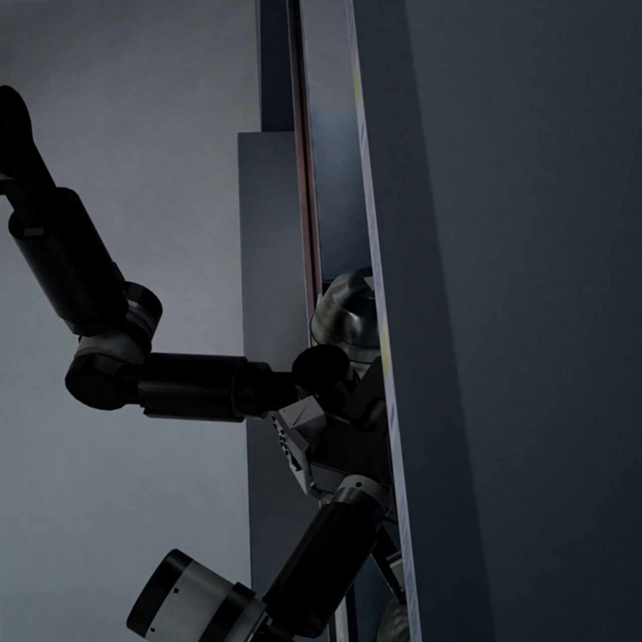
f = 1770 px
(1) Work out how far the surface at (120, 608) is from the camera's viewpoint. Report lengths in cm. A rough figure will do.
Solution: 292 cm
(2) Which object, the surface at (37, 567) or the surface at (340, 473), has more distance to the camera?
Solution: the surface at (37, 567)
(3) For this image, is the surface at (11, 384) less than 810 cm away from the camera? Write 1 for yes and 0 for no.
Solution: 1
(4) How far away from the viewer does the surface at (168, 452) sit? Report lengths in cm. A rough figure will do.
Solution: 315 cm
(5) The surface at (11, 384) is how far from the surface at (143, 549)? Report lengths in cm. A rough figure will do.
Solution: 46 cm
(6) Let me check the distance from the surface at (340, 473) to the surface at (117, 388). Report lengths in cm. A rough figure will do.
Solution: 65 cm
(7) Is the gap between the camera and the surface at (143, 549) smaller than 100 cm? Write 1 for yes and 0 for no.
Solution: 0
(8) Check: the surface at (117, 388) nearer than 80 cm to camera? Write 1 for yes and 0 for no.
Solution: 0
